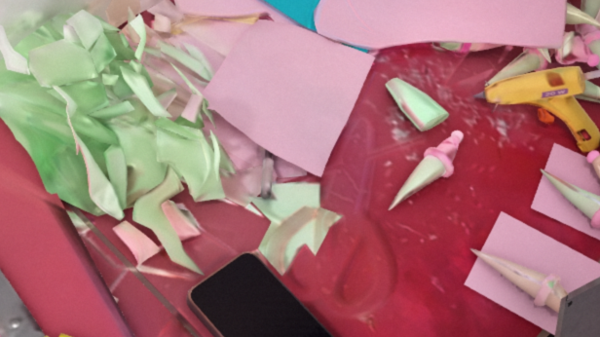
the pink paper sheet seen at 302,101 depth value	83.8cm
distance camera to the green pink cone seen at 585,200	79.8cm
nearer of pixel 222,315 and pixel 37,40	Pixel 222,315
